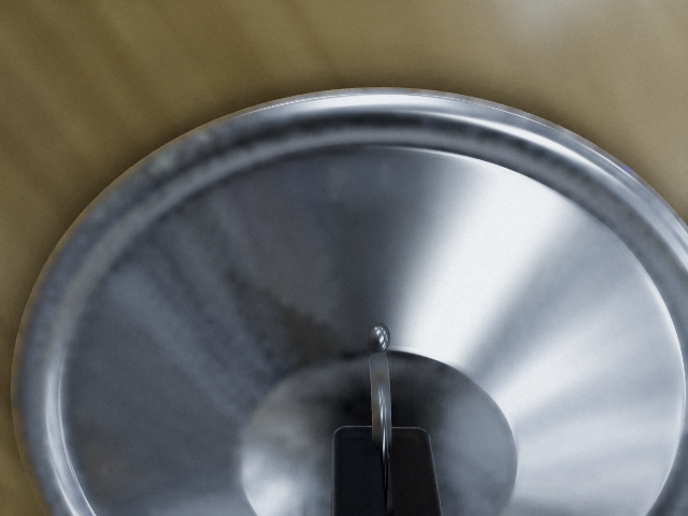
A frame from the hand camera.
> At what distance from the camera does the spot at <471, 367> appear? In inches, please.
4.5 in
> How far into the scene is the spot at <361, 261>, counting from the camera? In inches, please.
4.3 in
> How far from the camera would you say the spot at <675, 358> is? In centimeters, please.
12.1 cm
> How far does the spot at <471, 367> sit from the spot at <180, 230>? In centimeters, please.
4.9 cm
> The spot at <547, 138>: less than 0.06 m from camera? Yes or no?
no
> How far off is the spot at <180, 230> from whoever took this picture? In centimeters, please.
11.1 cm
